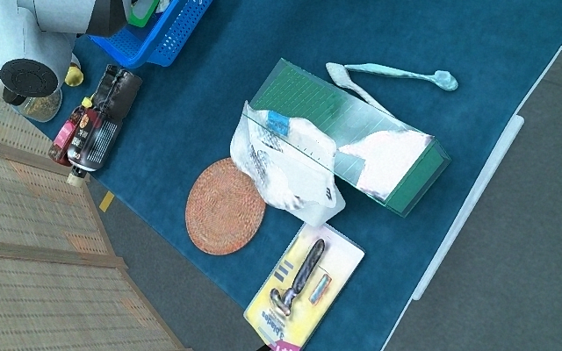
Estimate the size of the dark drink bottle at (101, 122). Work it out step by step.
Actual size: about 22.4 cm
Opposite edges: (76, 176), (126, 70)
Apparent size = sqrt((126 - 76)^2 + (176 - 70)^2) = 117 px
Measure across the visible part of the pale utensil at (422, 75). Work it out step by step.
Actual size: about 13.5 cm
Opposite edges: (364, 64), (457, 82)
Apparent size = sqrt((457 - 364)^2 + (82 - 64)^2) = 95 px
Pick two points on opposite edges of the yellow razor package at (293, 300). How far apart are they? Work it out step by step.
Actual size: about 19.0 cm
Opposite edges: (265, 343), (339, 231)
Apparent size = sqrt((339 - 265)^2 + (343 - 231)^2) = 134 px
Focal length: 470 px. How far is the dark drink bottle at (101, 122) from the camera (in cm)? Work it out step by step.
Depth = focal length * actual size / apparent size = 470 * 22.4 / 117 = 90.0 cm
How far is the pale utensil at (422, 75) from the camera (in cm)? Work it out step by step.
Depth = focal length * actual size / apparent size = 470 * 13.5 / 95 = 66.8 cm
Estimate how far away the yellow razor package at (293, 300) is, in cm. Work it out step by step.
Depth = focal length * actual size / apparent size = 470 * 19.0 / 134 = 66.6 cm
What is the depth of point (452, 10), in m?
0.65
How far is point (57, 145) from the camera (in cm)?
94.6
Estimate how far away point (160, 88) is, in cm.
90.7
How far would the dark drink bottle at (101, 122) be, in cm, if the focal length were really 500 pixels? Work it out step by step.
Depth = focal length * actual size / apparent size = 500 * 22.4 / 117 = 95.7 cm
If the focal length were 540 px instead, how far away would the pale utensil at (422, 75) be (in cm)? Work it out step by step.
Depth = focal length * actual size / apparent size = 540 * 13.5 / 95 = 76.7 cm
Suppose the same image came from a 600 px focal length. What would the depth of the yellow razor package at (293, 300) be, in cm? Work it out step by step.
Depth = focal length * actual size / apparent size = 600 * 19.0 / 134 = 85.1 cm
